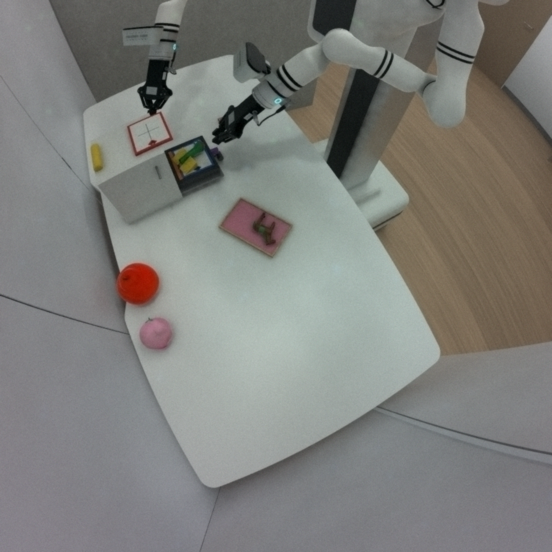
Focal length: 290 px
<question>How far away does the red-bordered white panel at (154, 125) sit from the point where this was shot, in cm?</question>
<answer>The depth is 49.2 cm.</answer>
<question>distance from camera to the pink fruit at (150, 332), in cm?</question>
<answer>It's 48.8 cm away.</answer>
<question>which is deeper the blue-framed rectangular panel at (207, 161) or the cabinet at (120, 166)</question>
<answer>The more distant is the blue-framed rectangular panel.</answer>
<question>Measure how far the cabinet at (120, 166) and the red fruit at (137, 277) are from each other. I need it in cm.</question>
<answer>I get 22.1 cm.</answer>
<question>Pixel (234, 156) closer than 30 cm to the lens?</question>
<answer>no</answer>
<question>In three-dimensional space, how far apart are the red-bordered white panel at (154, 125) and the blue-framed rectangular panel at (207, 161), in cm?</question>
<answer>~16.2 cm</answer>
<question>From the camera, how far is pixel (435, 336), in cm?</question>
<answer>132.8 cm.</answer>
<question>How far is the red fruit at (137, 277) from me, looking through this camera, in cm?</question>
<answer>About 50.1 cm from the camera.</answer>
